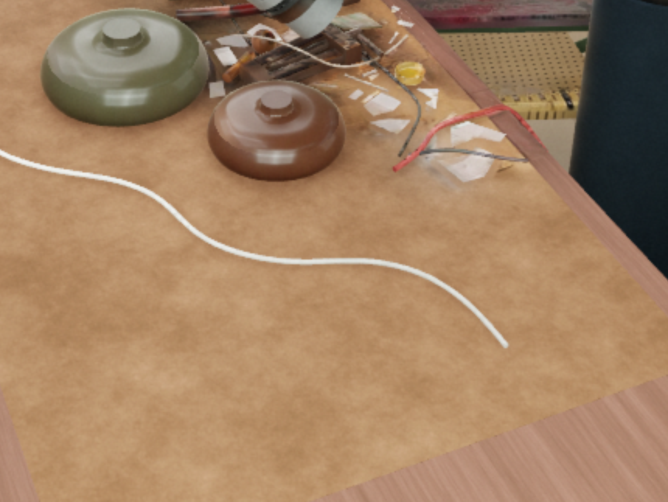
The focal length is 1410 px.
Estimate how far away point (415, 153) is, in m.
1.387
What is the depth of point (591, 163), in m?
1.680
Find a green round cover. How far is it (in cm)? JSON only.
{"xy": [100, 80], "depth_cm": 143.1}
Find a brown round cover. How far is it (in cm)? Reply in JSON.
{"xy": [289, 122], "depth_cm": 137.9}
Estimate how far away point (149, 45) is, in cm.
147.3
